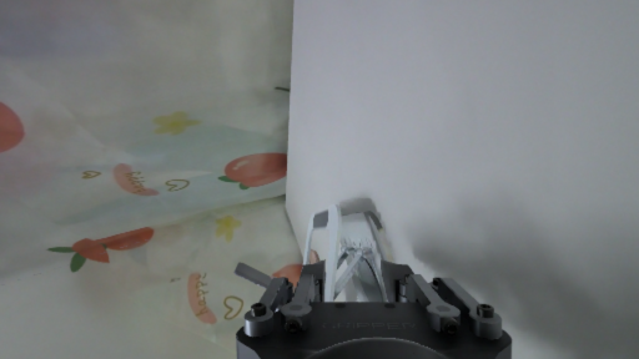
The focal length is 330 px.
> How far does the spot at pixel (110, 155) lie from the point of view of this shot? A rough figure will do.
Maybe 57 cm.
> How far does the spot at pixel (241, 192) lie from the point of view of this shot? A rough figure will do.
Maybe 85 cm.
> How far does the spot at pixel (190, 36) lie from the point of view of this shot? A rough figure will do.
Maybe 39 cm.
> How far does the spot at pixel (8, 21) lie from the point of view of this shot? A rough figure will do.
Maybe 32 cm.
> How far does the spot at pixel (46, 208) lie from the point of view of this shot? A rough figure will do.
Maybe 63 cm.
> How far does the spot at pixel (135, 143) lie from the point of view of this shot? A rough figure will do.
Maybe 56 cm.
